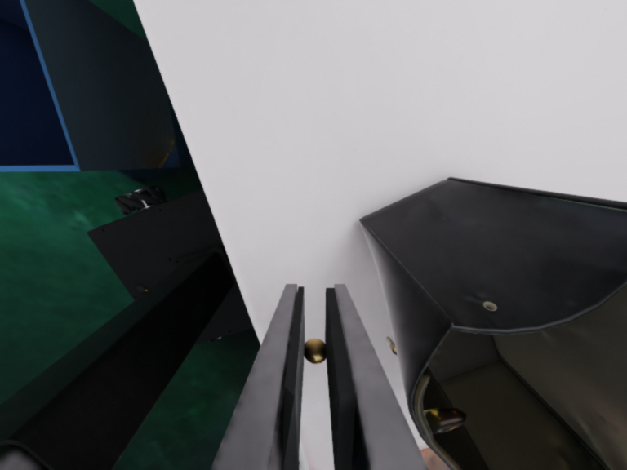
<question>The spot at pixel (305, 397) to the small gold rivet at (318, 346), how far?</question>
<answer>~28.5 cm.</answer>
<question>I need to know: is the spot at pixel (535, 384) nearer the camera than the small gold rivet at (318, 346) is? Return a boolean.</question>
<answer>False</answer>
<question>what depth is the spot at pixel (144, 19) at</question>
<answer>~16.8 cm.</answer>
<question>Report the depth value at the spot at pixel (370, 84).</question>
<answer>~18.1 cm.</answer>
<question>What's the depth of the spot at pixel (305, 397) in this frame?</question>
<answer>~29.7 cm.</answer>
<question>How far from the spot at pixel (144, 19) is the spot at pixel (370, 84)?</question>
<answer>~18.2 cm.</answer>
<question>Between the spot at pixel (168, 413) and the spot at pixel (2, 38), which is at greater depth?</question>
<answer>The spot at pixel (168, 413).</answer>
